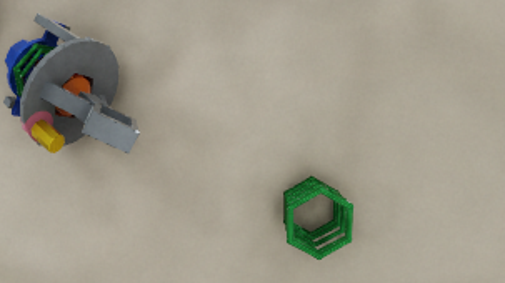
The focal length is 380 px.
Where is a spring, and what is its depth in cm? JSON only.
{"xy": [347, 223], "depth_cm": 18.1}
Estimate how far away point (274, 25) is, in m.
0.20
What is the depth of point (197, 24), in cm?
20.3
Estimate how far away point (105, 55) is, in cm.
18.1
